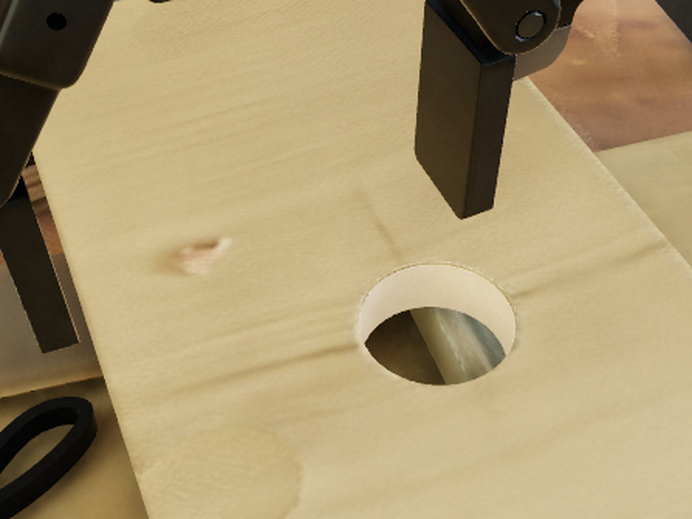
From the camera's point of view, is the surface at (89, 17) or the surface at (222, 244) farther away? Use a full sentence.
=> Of the surface at (222, 244) and the surface at (89, 17), the more distant from the viewpoint is the surface at (222, 244).
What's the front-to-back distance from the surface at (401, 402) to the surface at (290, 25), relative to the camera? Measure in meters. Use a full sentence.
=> The front-to-back separation from the surface at (401, 402) back to the surface at (290, 25) is 0.10 metres.
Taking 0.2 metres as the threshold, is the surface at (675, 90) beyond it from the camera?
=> Yep.
